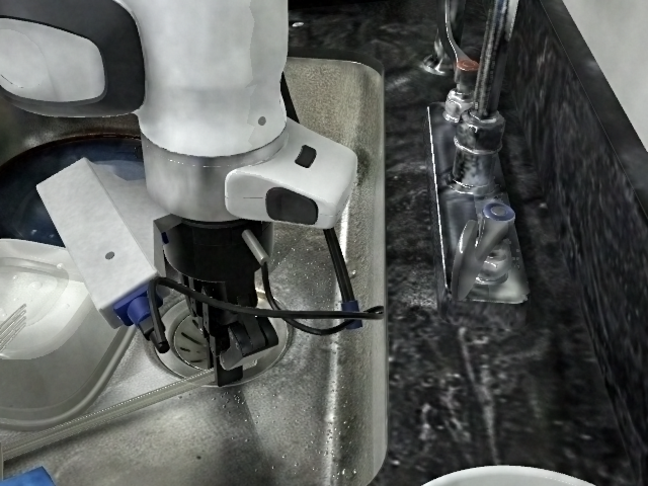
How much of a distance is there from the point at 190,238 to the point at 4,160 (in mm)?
430

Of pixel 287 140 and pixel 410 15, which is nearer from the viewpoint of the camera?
pixel 287 140

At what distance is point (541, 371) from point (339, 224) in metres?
0.373

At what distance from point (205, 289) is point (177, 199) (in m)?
0.091

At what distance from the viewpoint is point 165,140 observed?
0.431 metres

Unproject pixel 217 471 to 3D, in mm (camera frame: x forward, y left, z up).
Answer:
(536, 75, -159)

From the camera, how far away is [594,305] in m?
0.446

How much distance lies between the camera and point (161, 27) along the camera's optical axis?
15.25 inches

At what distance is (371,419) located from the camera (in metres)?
0.541

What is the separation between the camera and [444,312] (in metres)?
0.457

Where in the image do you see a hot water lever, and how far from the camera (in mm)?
(461, 70), 595 mm

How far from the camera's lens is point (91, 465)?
536mm

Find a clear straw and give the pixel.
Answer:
[97,417]

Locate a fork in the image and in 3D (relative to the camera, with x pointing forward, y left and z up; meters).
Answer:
[13,320], at (0.447, 0.181, -0.045)

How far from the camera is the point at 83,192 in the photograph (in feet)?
1.553

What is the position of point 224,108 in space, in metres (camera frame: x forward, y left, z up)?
(0.417, 0.054, 0.073)

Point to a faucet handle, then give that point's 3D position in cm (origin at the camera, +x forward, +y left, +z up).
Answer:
(466, 273), at (36.2, -6.7, -1.5)

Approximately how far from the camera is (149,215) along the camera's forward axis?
46.0 centimetres

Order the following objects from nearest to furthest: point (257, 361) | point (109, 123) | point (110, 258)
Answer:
point (110, 258), point (257, 361), point (109, 123)

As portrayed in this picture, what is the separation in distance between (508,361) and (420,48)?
44.1 cm
